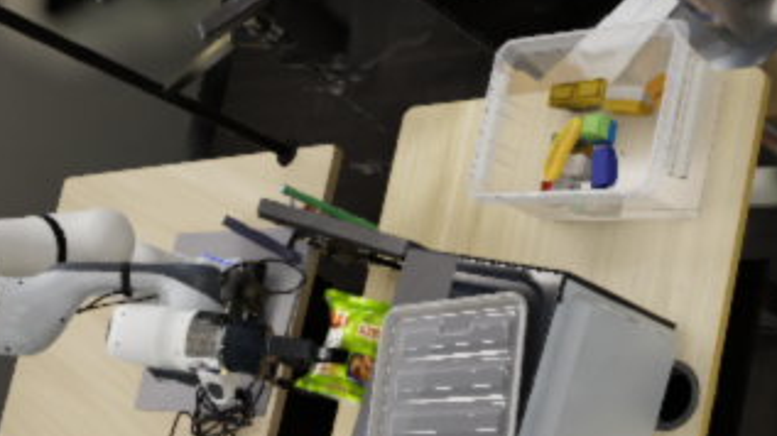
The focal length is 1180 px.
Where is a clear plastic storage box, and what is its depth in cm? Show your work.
Pixel: (508, 128)
Opposite edges: (480, 120), (718, 120)
Size in pixels = 718 - 480 = 238 px
Actual size ≈ 32.8 cm
Distance = focal length × actual size / size in pixels = 1180 × 32.8 / 238 = 162.6 cm
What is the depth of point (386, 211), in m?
1.978
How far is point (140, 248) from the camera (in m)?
2.074
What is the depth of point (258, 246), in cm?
232.3
